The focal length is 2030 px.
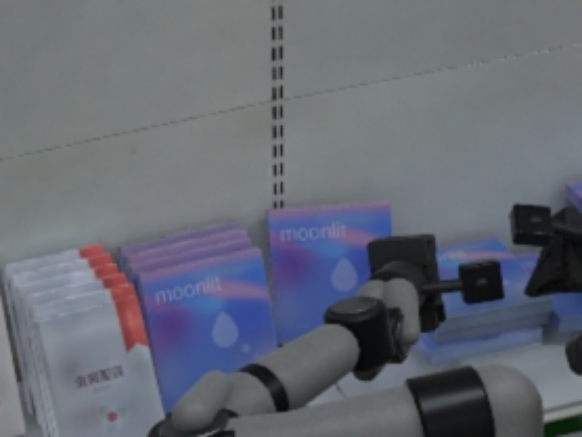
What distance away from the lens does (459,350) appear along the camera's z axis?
2.342 m

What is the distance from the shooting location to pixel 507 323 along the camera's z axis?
2.361m

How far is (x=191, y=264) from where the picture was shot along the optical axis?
88.41 inches

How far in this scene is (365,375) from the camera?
2026mm

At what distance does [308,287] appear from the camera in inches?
92.86

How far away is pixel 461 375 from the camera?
177.9 cm

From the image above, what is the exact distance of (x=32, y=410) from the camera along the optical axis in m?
2.243

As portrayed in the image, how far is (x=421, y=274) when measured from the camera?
2.153 m
